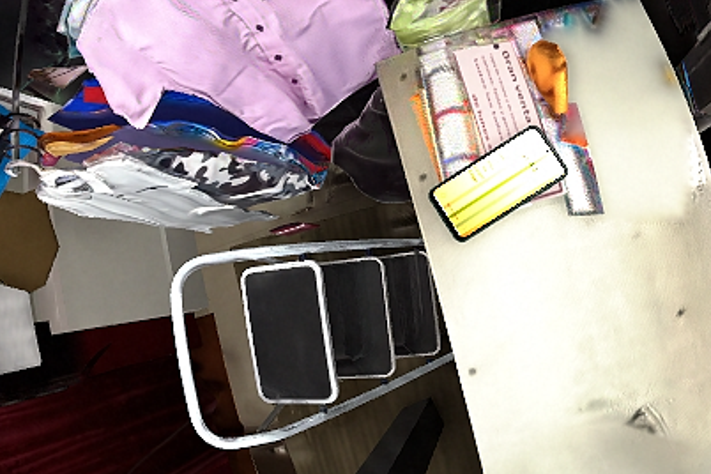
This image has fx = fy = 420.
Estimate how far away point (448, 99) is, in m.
0.529
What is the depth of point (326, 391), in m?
1.000
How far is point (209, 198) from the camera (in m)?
0.851
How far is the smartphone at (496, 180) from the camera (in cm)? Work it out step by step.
Actual size: about 8.0 cm
Endpoints: (481, 156), (515, 210)
Size in pixels = sqrt((515 - 481)^2 + (210 - 156)^2) = 64 px
Distance from the camera = focal length * actual size / size in pixels = 420 * 8.0 / 64 = 52.5 cm
